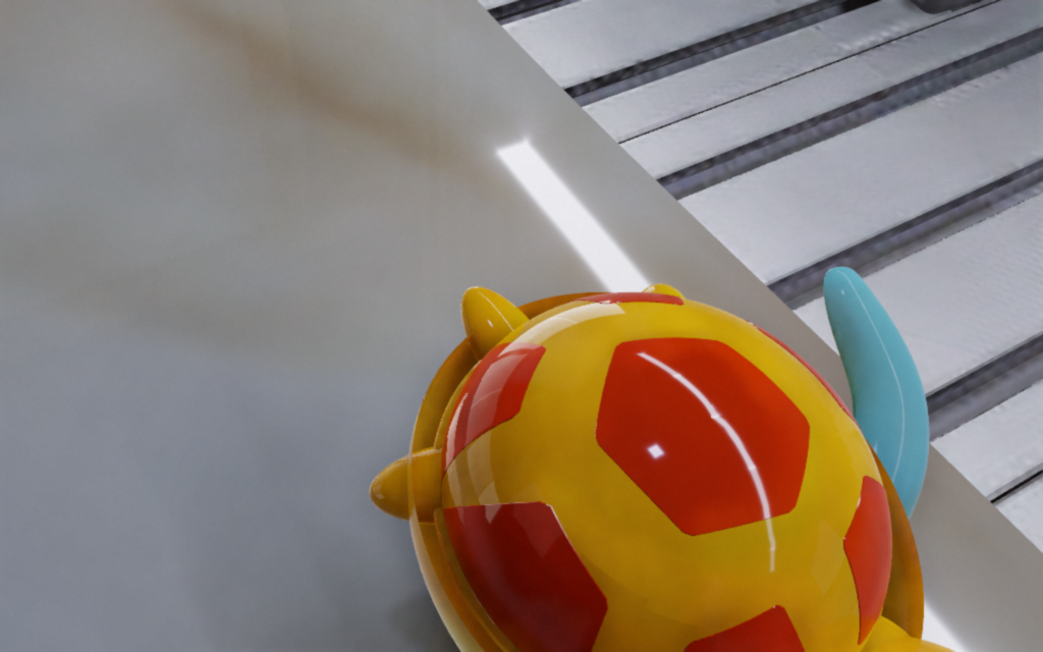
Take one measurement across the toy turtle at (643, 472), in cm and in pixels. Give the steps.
Physical size ≈ 8.7 cm
Opposite edges: (369, 487), (927, 457)
Size in the image = √((927 - 369)² + (487 - 457)²) = 559 px
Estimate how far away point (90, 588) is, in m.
0.19
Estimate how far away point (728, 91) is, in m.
0.29
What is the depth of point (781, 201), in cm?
26.3
